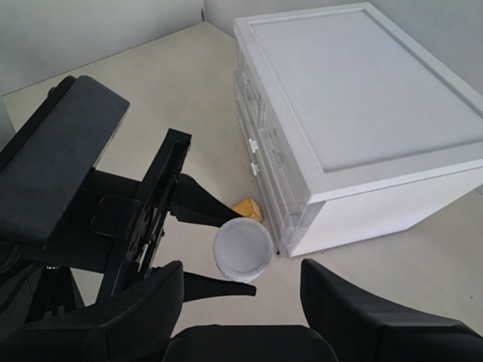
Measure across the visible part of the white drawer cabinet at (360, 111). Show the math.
Real size ≈ 39.4 cm
Edges: (335, 6), (389, 233)
Size in pixels = sqrt((389 - 335)^2 + (233 - 6)^2) = 233 px
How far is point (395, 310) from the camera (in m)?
0.064
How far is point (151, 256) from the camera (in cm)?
15.3
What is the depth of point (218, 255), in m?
0.132
